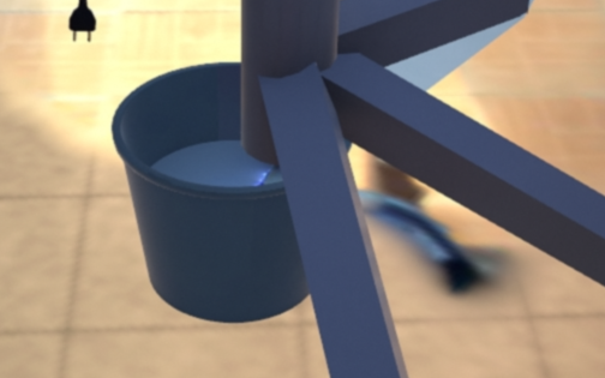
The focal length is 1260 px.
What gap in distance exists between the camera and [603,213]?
1344 millimetres

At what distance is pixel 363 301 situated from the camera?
44.59 inches

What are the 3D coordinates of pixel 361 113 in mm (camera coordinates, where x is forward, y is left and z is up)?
(1290, -61, 77)

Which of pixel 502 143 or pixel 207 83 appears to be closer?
pixel 502 143

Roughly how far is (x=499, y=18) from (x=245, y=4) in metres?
0.320

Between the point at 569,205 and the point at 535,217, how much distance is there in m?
0.037

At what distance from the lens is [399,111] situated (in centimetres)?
129.1

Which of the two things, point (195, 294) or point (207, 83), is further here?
point (207, 83)

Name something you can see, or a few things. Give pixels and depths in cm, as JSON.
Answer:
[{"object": "black cord", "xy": [81, 13], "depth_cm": 163.9}]

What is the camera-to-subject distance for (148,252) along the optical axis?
62.88 inches

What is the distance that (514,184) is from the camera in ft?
4.286

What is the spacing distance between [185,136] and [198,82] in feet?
0.256

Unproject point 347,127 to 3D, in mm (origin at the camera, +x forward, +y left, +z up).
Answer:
(1309, -47, 64)

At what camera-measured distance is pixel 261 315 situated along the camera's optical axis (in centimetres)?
159.8

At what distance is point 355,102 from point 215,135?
0.468 meters

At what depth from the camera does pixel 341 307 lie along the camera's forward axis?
3.727 feet

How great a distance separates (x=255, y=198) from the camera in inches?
56.98

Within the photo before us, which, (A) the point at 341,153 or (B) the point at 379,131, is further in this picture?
(B) the point at 379,131
